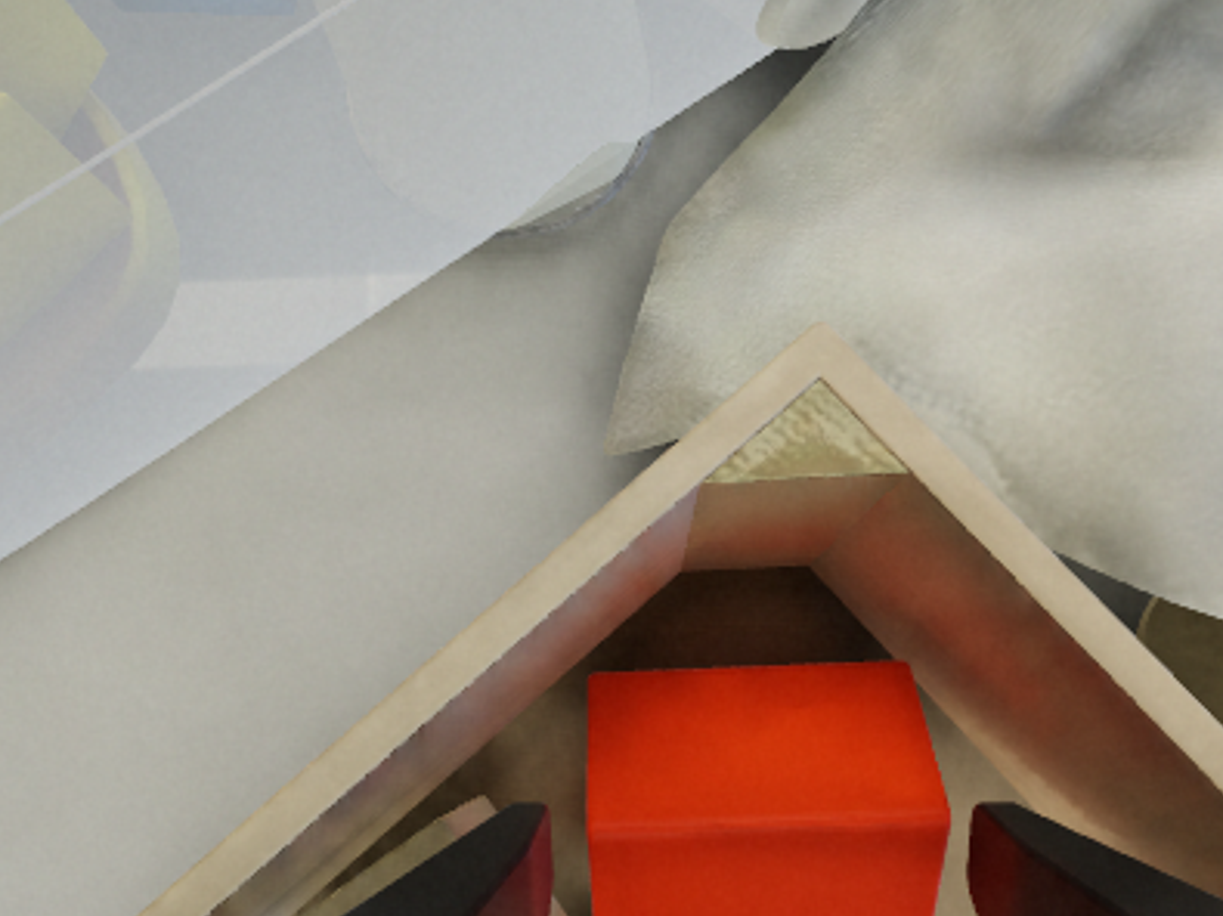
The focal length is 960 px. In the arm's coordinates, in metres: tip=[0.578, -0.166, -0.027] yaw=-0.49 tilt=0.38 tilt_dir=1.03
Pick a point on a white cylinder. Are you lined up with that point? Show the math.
White cylinder: at (583, 181)
Spot straight below the gripper: (733, 813)
Gap right in the picture ≈ -0.022 m
Gap up in the picture ≈ 0.096 m
Picture right, in the arm's axes = (cos(yaw), sin(yaw)) = (cos(-0.49), sin(-0.49)) = (0.882, -0.471)
Picture up, in the arm's axes = (-sin(yaw), cos(yaw)) = (0.471, 0.882)
Move = gap right × picture right + gap up × picture up = -0.022 × (0.882, -0.471) + 0.096 × (0.471, 0.882) = (0.026, 0.095) m
New position = tip + move = (0.578, -0.166) + (0.026, 0.095) = (0.604, -0.071) m
Length of the move = √(0.026² + 0.095²) = 0.098 m
Lined up (within 0.02 m)? 0.098 ≥ 0.02, so no
